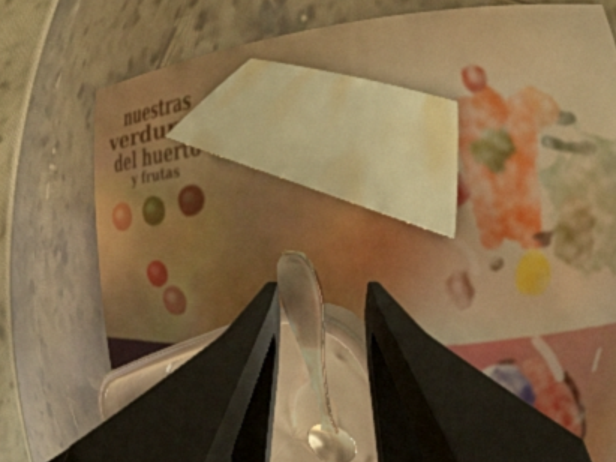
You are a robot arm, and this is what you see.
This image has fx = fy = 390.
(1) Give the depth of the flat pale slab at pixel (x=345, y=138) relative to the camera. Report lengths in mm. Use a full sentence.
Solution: Measured from the camera, the flat pale slab at pixel (x=345, y=138) is 166 millimetres away.
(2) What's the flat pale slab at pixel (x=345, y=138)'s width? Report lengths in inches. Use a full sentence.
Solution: Width-wise, the flat pale slab at pixel (x=345, y=138) comes in at 2.1 inches.
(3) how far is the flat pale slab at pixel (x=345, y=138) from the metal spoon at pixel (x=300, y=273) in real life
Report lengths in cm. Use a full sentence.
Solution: A straight line from the metal spoon at pixel (x=300, y=273) to the flat pale slab at pixel (x=345, y=138) would be 8.0 centimetres long.
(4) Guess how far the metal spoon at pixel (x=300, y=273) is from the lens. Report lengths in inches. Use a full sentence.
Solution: Measured from the camera, the metal spoon at pixel (x=300, y=273) is 4.0 inches away.
